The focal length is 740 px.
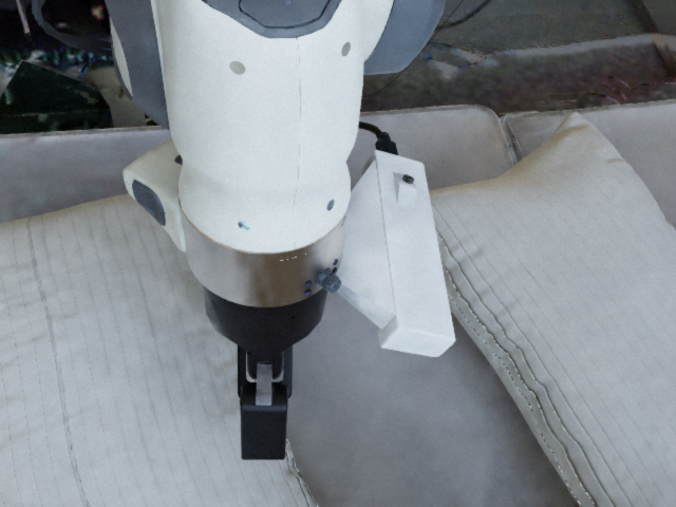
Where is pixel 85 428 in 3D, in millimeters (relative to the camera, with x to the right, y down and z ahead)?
(-185, 128, 541)

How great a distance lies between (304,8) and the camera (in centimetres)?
27.3

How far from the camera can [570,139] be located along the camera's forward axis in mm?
786

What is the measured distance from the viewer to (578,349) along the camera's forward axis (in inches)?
25.44

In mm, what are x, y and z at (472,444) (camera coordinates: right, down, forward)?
(132, 187, 727)

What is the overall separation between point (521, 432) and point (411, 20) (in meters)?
0.489

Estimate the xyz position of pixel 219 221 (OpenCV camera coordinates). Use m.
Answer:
(-0.056, -0.015, 0.347)

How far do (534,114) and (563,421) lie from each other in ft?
1.476

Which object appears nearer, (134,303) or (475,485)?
(134,303)

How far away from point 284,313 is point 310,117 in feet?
0.466

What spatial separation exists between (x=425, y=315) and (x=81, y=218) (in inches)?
14.69

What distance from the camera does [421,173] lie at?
46.8 centimetres

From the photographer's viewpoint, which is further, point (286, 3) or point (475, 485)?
point (475, 485)

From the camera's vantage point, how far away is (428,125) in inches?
36.63

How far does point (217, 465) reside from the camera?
558mm

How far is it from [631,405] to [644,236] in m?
0.167

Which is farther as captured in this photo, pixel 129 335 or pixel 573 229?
pixel 573 229

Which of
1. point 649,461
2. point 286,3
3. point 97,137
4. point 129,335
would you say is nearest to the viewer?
point 286,3

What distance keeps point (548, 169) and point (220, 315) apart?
0.455 metres

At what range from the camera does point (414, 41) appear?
39.6 cm

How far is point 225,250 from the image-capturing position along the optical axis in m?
0.356

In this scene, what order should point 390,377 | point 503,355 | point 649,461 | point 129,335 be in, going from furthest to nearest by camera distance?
point 390,377 > point 503,355 > point 649,461 > point 129,335

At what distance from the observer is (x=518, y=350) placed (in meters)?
0.672
